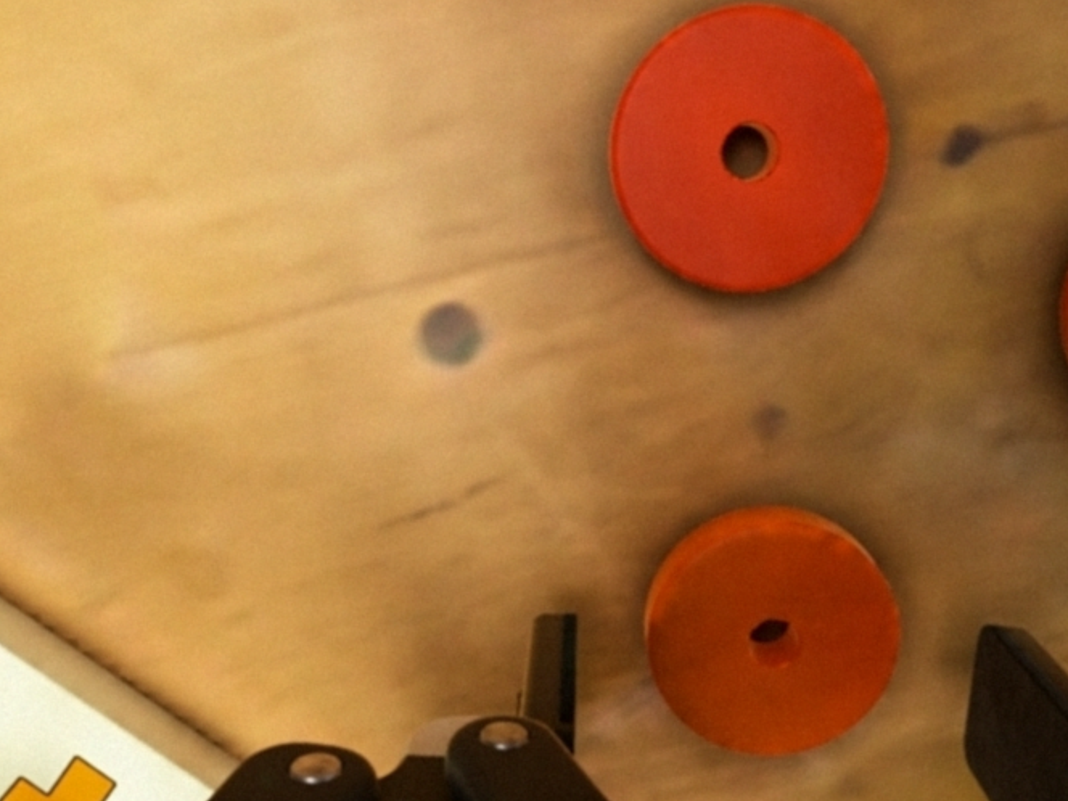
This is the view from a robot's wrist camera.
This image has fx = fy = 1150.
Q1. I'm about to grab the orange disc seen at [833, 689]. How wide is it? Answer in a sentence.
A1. For the orange disc seen at [833, 689], the width is 3.8 centimetres.

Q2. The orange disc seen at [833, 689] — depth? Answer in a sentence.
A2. The depth at the orange disc seen at [833, 689] is 17.2 centimetres.

